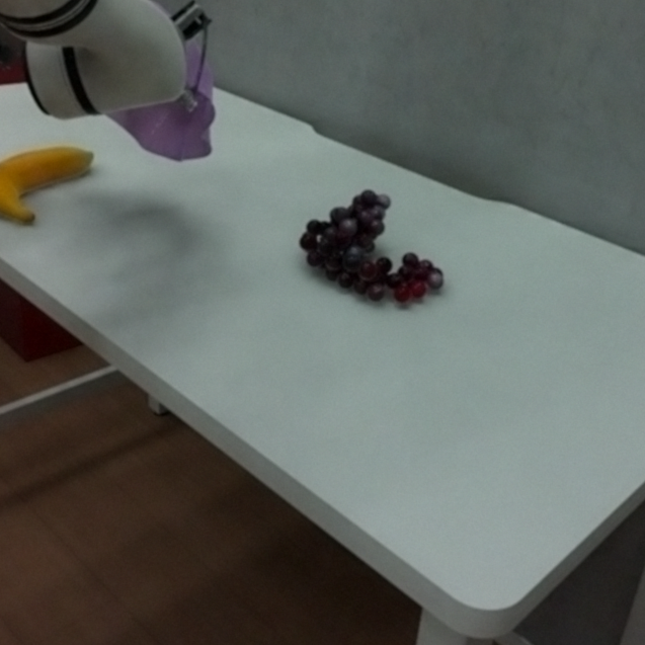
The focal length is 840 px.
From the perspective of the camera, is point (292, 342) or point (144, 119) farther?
point (144, 119)

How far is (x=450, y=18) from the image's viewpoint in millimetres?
1116

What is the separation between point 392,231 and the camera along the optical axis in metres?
1.007

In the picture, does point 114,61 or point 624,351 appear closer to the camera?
point 114,61

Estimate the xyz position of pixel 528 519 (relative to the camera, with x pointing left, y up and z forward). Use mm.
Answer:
(-143, -137, 584)

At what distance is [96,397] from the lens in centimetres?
193.8

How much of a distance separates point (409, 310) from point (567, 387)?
0.588 ft

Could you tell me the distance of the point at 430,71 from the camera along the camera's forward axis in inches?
45.89

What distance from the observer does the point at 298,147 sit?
1257 mm

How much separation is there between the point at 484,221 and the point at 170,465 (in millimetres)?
956

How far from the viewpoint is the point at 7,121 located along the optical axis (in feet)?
4.095

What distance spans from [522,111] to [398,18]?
24.6 centimetres

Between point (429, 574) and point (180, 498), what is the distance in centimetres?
119.7

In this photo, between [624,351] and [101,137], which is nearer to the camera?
[624,351]

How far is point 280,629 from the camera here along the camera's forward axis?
141.9 cm

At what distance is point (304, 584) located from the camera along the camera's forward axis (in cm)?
150.2

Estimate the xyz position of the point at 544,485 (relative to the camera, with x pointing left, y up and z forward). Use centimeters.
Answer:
(-16.3, -12.0, 61.7)

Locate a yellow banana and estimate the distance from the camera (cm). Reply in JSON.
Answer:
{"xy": [36, 174], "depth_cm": 102.1}
